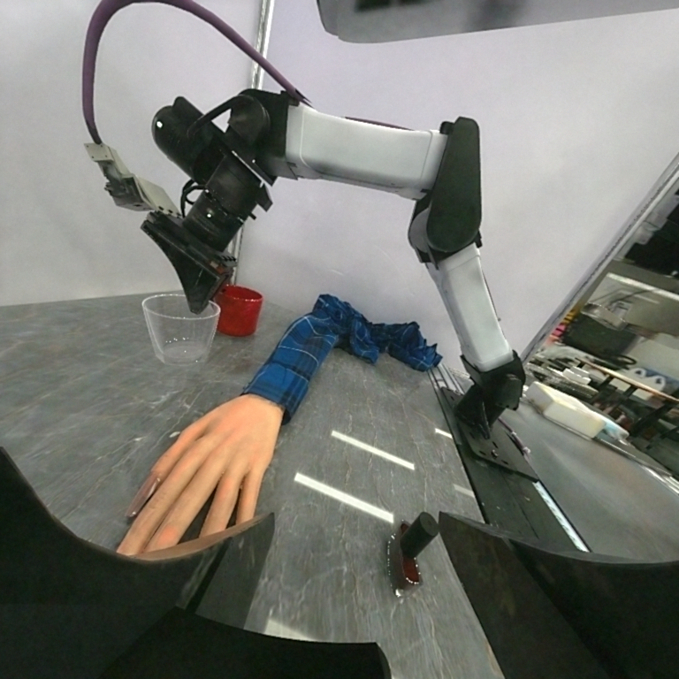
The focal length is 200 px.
Let me know the depth of the dark red nail polish bottle seen at [398, 569]. Answer in cm. Number only.
Answer: 15.7
Between the black nail polish cap seen at [426, 533] and the clear glass seen at [186, 347], which is further from where the shot was taken?
Answer: clear glass
Can you tell me whether pixel [510, 643] or pixel [406, 358] is closer to the camera?
Answer: pixel [510, 643]
